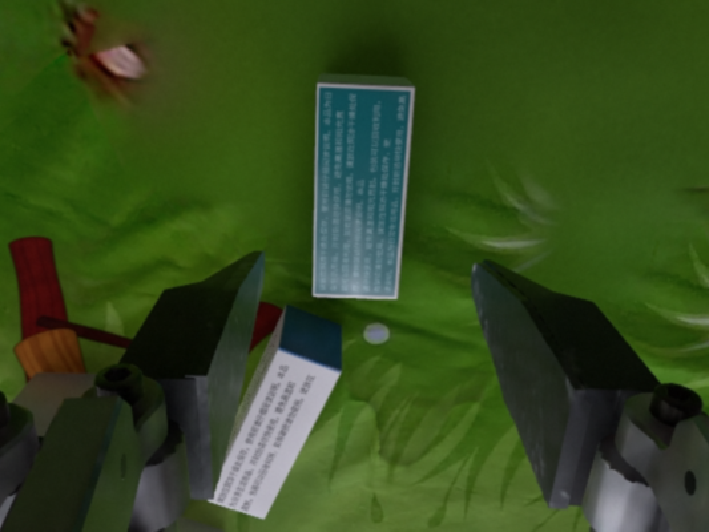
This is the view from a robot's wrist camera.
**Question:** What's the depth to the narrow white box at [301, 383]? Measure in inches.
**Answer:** 8.1 inches

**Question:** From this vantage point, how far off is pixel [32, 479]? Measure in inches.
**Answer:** 1.9 inches

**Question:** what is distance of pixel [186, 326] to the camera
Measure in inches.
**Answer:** 3.5 inches

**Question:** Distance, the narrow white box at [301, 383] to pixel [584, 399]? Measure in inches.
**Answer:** 5.4 inches

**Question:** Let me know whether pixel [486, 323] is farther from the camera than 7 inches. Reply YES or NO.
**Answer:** NO

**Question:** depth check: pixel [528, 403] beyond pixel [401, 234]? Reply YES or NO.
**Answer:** NO

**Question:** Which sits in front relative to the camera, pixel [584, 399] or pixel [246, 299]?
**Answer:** Pixel [584, 399]

